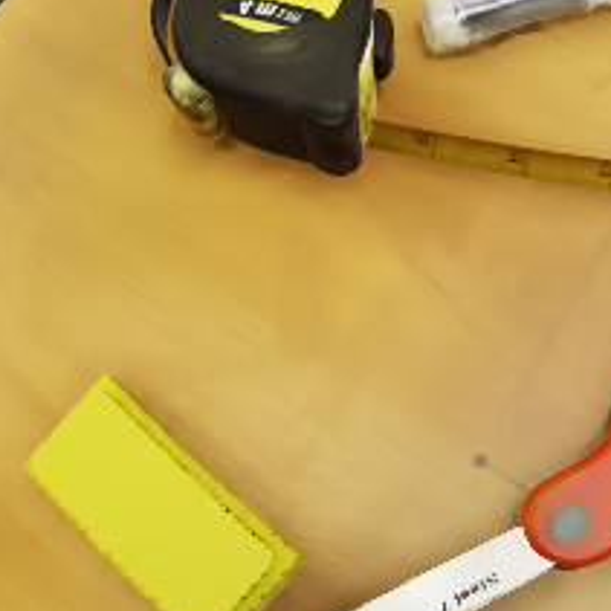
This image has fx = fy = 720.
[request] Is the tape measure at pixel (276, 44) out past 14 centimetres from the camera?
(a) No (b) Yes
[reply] b
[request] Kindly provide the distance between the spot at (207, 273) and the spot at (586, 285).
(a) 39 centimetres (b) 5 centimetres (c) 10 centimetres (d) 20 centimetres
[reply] c
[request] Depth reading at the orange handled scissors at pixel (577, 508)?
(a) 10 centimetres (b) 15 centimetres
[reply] b
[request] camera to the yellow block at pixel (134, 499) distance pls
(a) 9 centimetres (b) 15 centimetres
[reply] b
